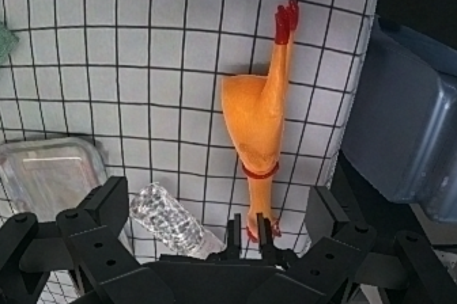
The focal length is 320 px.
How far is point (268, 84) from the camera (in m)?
0.277
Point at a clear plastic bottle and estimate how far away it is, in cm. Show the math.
Pixel: (166, 220)
Endpoints: (161, 242), (190, 211)
Span in the image = sqrt((190 - 161)^2 + (242 - 211)^2) = 42 px
Real span: about 5.7 cm
Distance = focal length * real span / span in the image = 320 * 5.7 / 42 = 43.4 cm
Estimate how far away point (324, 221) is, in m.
0.123
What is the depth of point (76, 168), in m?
0.421
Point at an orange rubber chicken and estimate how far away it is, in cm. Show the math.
Pixel: (260, 143)
Endpoints: (224, 116), (284, 121)
Span in the image = sqrt((284 - 224)^2 + (121 - 116)^2) = 60 px
Real span: about 6.0 cm
Distance = focal length * real span / span in the image = 320 * 6.0 / 60 = 32.0 cm
